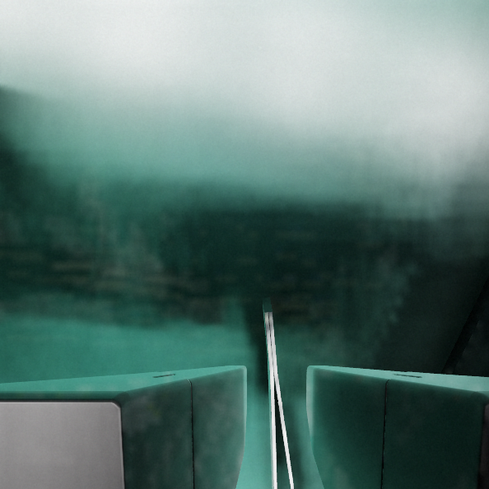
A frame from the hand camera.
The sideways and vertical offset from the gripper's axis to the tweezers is 0.0 inches left and 0.5 inches down.
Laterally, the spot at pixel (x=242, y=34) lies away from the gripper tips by 0.3 inches left.
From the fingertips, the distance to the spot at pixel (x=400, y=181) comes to 2.3 inches.
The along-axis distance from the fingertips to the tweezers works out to 0.9 inches.
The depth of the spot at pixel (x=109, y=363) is 5.5 inches.
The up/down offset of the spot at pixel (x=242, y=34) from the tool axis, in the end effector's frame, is 3.0 inches up.
